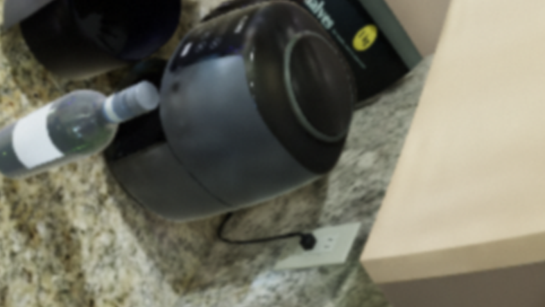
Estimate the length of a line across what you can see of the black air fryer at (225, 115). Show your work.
True size ≈ 37.9 cm
Opposite edges: (104, 164), (348, 66)
Size in pixels = sqrt((348 - 104)^2 + (164 - 66)^2) = 263 px
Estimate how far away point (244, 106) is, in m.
0.70
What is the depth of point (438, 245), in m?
0.25
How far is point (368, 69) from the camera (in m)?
1.04
